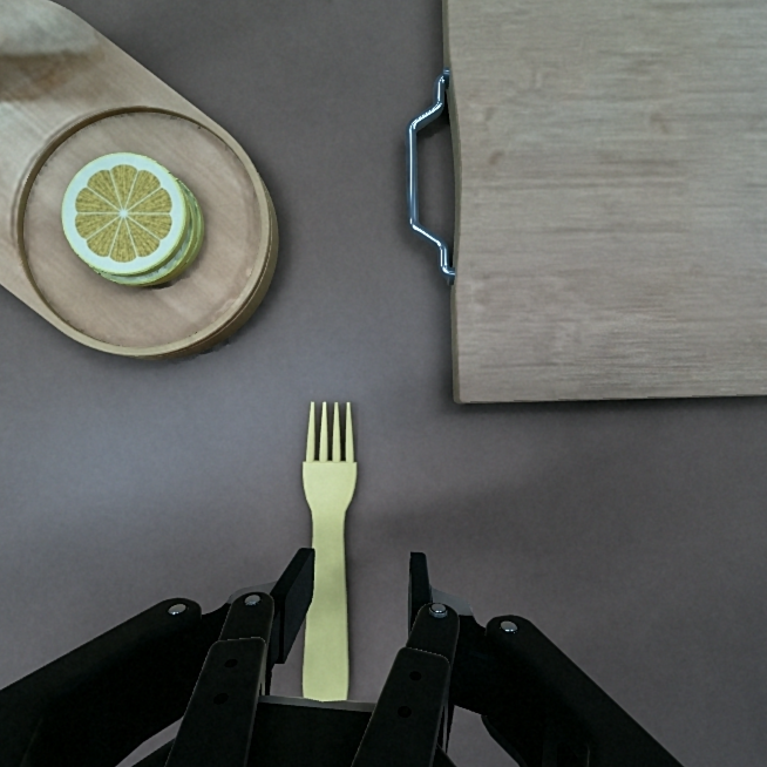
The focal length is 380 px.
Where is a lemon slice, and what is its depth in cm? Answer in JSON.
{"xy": [138, 231], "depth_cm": 17.7}
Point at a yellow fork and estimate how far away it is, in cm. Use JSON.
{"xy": [318, 481], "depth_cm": 19.7}
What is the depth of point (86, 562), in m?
0.200
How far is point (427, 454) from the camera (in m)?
0.203
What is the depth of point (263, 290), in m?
0.197
